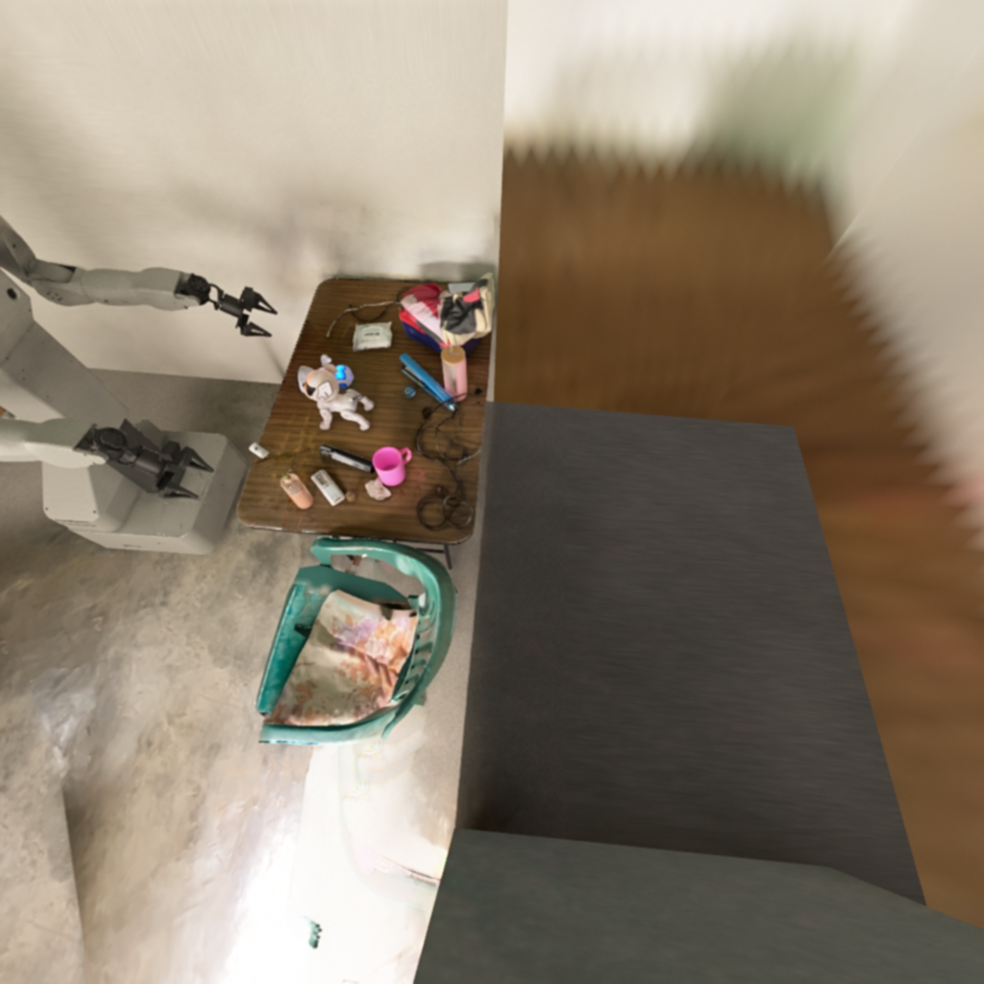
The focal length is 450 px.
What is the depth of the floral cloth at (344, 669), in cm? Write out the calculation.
Actual size ≈ 29.9 cm
Edges: (302, 648), (393, 694)
Size in the image = √((393 - 302)² + (694 - 648)²) = 102 px
Depth = focal length · actual size / size in the image = 450 · 29.9 / 102 = 131.9 cm
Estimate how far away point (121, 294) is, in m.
1.331
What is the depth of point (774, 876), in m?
1.332
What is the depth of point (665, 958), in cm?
75.4
